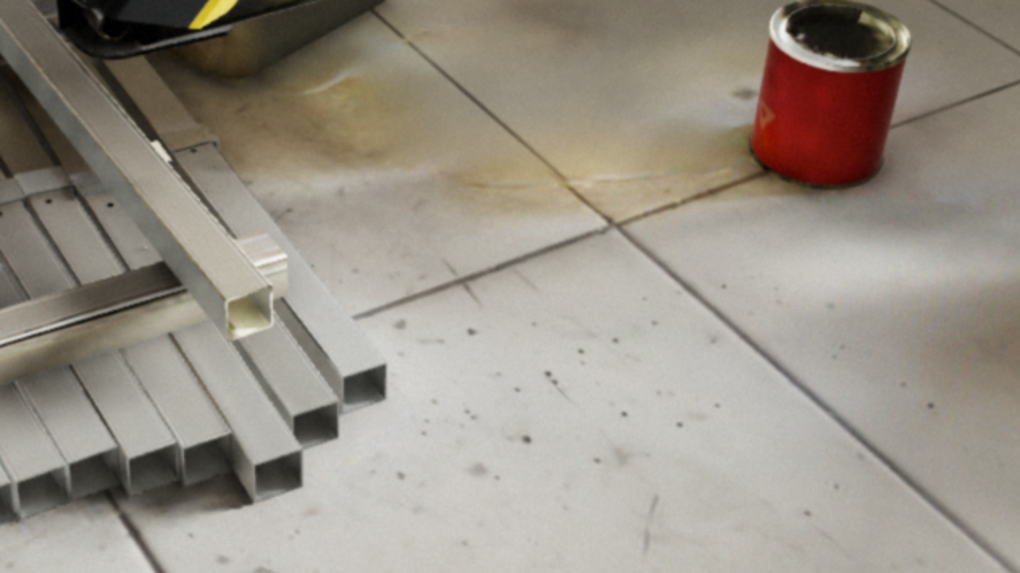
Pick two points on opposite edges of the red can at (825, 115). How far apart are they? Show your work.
Actual size: about 6.7 cm
Endpoints: (757, 102), (889, 129)
Size in the image = sqrt((889 - 757)^2 + (129 - 102)^2) = 135 px
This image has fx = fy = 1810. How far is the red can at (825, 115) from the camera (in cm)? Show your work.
Distance from the camera = focal length * actual size / size in the image = 1810 * 6.7 / 135 = 89.8 cm
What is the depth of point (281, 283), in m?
0.827
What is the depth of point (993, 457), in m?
0.782
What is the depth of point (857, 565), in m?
0.733
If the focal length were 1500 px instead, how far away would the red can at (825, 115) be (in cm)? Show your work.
Distance from the camera = focal length * actual size / size in the image = 1500 * 6.7 / 135 = 74.4 cm
